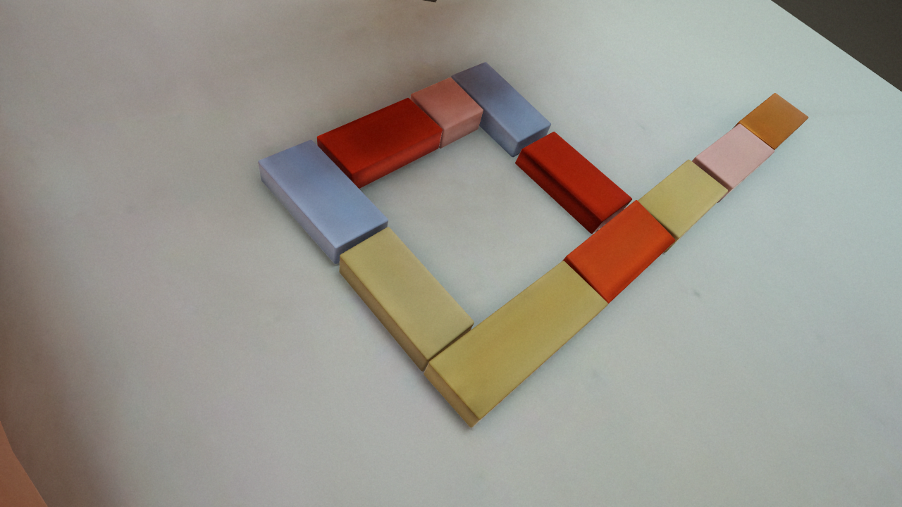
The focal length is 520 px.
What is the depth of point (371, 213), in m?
0.230
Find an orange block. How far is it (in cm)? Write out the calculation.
Location: (772, 122)
Edge pixels: (756, 107), (786, 139)
Span in pixels = √((786 − 756)² + (139 − 107)²) = 44 px
True span ≈ 2.9 cm
Depth = focal length × true span ÷ span in pixels = 520 × 2.9 ÷ 44 = 34.3 cm
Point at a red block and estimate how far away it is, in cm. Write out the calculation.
Location: (412, 129)
Edge pixels: (368, 114), (396, 169)
Span in pixels = √((396 − 368)² + (169 − 114)²) = 62 px
True span ≈ 3.1 cm
Depth = focal length × true span ÷ span in pixels = 520 × 3.1 ÷ 62 = 26.0 cm
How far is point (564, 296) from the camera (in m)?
0.229
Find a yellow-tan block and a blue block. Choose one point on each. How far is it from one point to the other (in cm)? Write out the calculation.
Yellow-tan block: pixel (381, 263), depth ≈ 21.9 cm
Blue block: pixel (338, 202), depth ≈ 23.0 cm
Difference across the image ≈ 3.4 cm
Depth difference = 23.0 − 21.9 = 1.1 cm
Total distance = √(difference across the image² + depth difference²) = √(3.4² + 1.1²) = 3.6 cm
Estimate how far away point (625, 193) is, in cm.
27.4
